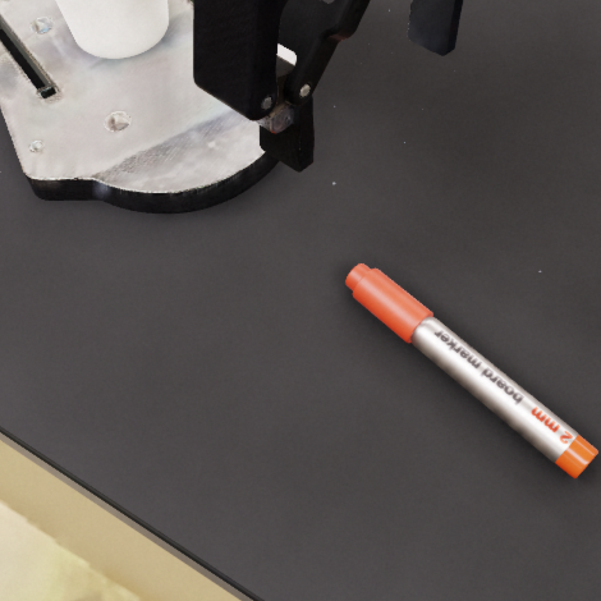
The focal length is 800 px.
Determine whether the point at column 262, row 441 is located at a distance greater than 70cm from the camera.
Nope.
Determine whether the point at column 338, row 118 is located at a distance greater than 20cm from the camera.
Yep.
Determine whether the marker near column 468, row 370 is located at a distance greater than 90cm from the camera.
Nope.
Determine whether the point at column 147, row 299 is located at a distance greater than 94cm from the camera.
Nope.
